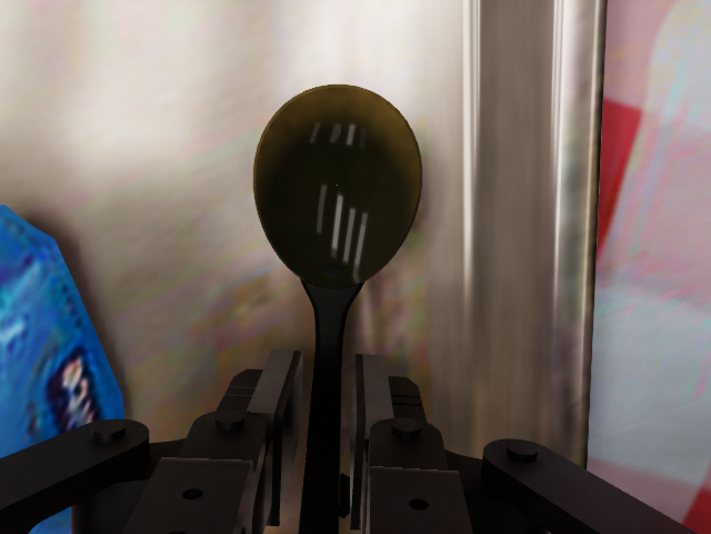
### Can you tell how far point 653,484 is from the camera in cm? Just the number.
17.5

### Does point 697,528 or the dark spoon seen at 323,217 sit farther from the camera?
point 697,528

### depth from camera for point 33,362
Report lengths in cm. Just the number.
14.9

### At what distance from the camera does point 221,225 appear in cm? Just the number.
15.9

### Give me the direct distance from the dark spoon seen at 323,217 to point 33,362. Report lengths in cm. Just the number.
6.7

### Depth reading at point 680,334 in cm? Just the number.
16.6

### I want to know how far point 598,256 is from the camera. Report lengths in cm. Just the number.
16.2

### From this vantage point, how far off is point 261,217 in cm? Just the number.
14.6

